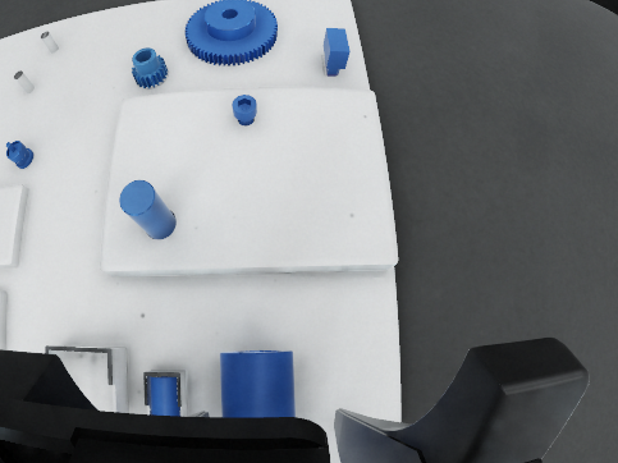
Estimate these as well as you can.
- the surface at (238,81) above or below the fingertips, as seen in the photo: above
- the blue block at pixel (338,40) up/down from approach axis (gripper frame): up by 161 mm
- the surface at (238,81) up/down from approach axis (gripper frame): up by 135 mm
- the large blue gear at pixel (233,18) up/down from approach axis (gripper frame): up by 179 mm
